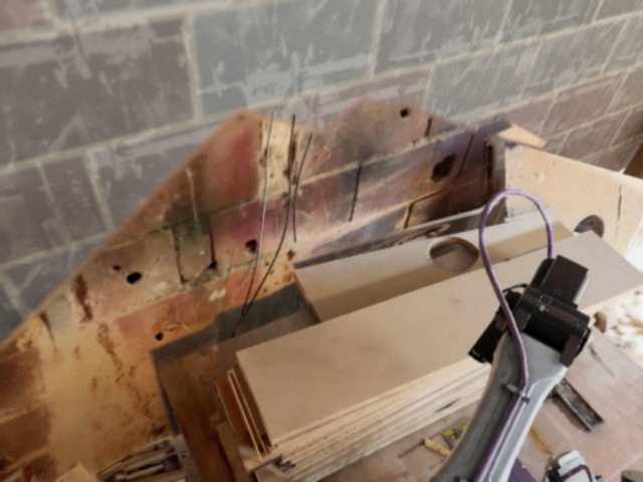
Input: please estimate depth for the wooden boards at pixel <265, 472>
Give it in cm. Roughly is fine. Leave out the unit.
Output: 83
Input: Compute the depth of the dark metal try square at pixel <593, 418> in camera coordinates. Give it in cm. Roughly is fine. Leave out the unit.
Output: 99
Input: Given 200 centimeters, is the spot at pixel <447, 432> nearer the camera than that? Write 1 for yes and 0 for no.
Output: 1
